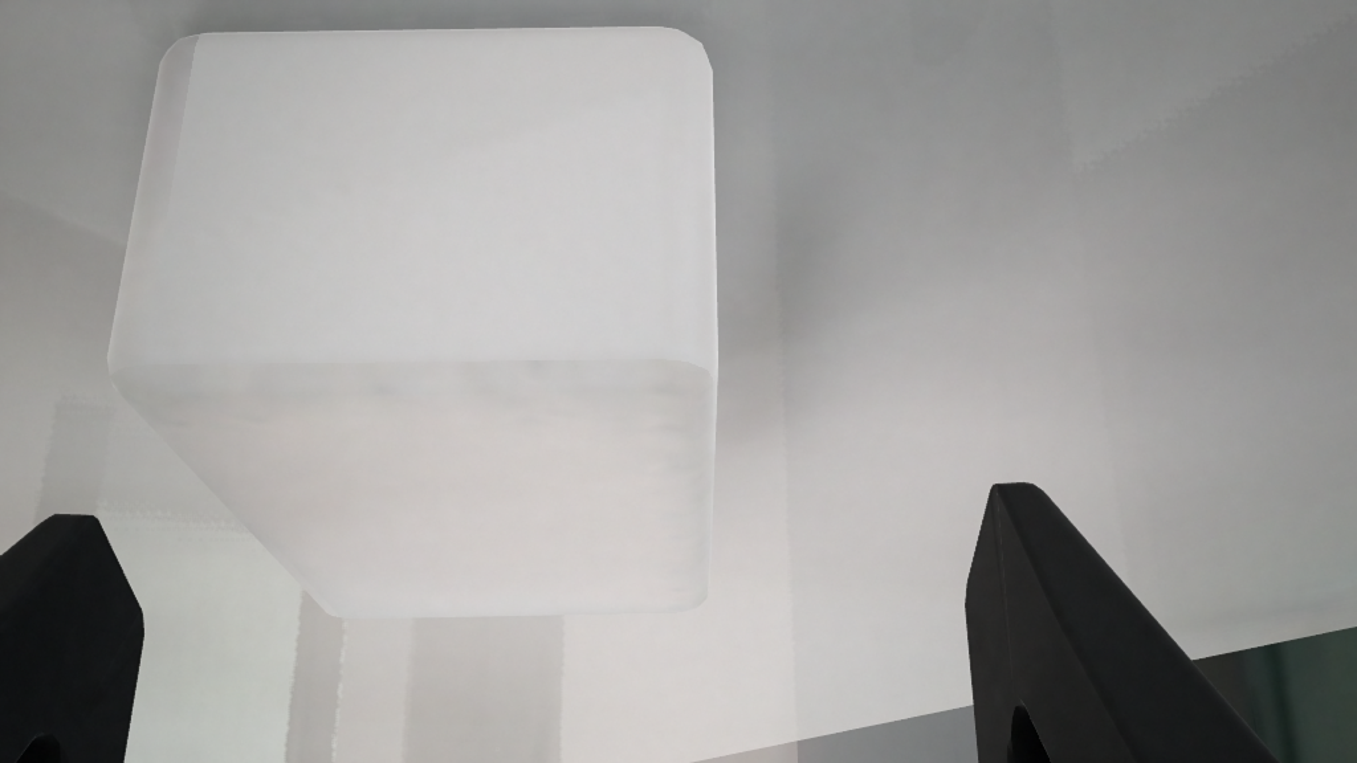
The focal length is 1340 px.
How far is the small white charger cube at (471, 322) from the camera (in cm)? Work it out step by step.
True size ≈ 3.2 cm
Edges: (112, 328), (716, 319)
Size in the image = √((716 - 112)² + (328 - 319)²) = 604 px
Depth = focal length · true size / size in the image = 1340 · 3.2 / 604 = 7.1 cm
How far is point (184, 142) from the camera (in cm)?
7.4
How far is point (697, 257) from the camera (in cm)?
7.2
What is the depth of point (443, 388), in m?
0.070
